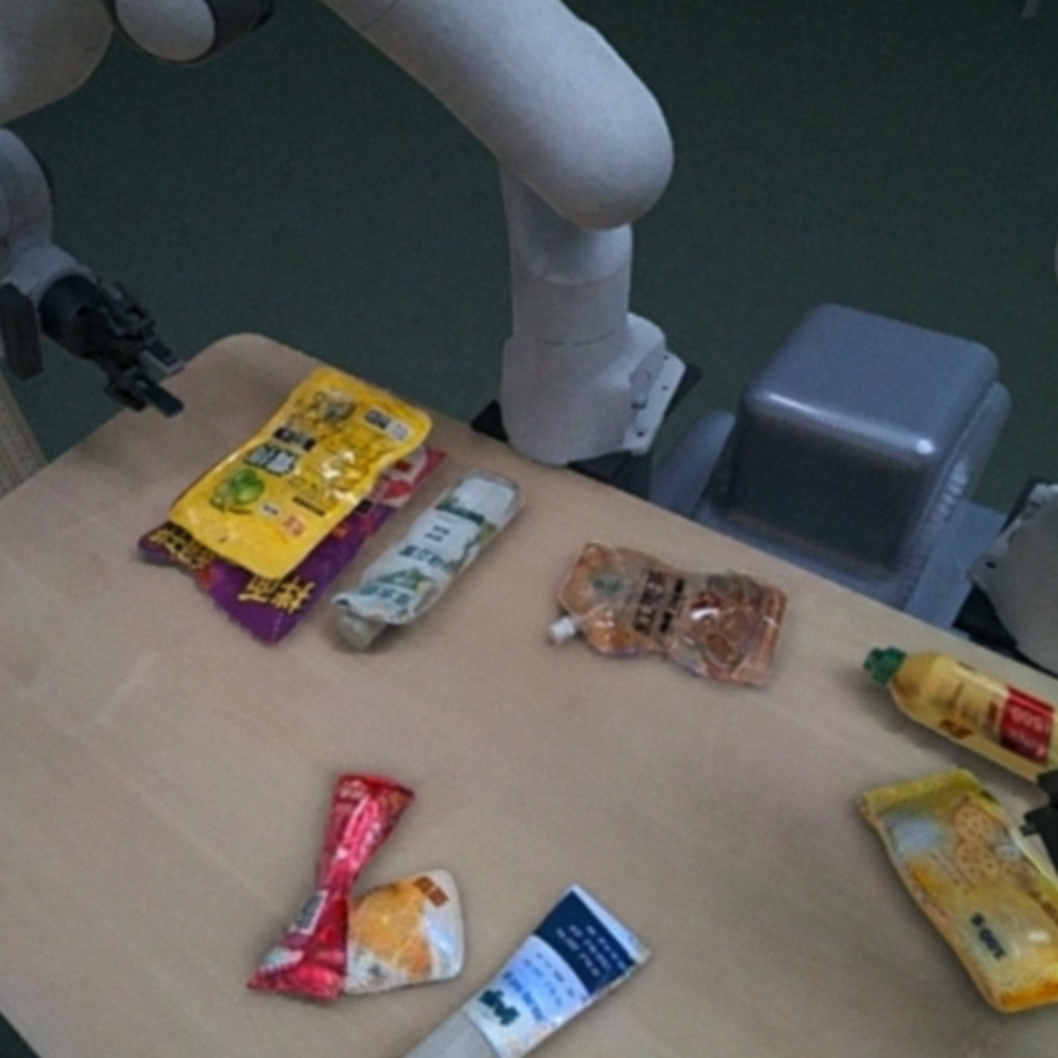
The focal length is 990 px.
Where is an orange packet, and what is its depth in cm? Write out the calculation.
Position in the image: (412, 923)
Endpoints: (347, 941), (461, 920)
Span in the image = √((461 − 347)² + (941 − 920)²) = 116 px
True span ≈ 8.4 cm
Distance = focal length × true span ÷ span in the image = 990 × 8.4 ÷ 116 = 71.7 cm
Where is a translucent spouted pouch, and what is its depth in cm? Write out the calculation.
Position in the image: (618, 618)
Endpoints: (563, 584), (777, 637)
Span in the image = √((777 − 563)² + (637 − 584)²) = 220 px
True span ≈ 18.7 cm
Distance = focal length × true span ÷ span in the image = 990 × 18.7 ÷ 220 = 84.2 cm
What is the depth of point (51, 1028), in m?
0.710
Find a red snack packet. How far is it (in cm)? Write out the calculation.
Position in the image: (293, 964)
Endpoints: (293, 991), (387, 779)
Span in the image = √((387 − 293)² + (991 − 779)²) = 232 px
True span ≈ 17.3 cm
Distance = focal length × true span ÷ span in the image = 990 × 17.3 ÷ 232 = 73.8 cm
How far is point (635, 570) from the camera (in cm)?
88.4
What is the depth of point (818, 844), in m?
0.729
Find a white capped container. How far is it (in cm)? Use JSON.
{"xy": [572, 933], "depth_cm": 69.4}
